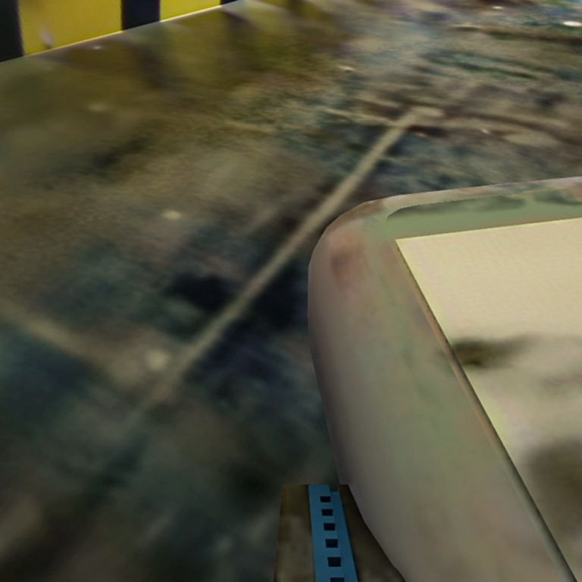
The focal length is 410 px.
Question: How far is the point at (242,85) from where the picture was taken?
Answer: roughly 20.9 in

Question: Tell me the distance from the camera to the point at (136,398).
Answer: roughly 7.6 in

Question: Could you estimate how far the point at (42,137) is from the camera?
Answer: roughly 16.2 in

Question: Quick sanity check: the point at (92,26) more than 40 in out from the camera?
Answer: no

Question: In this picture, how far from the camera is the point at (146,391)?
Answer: roughly 7.7 in

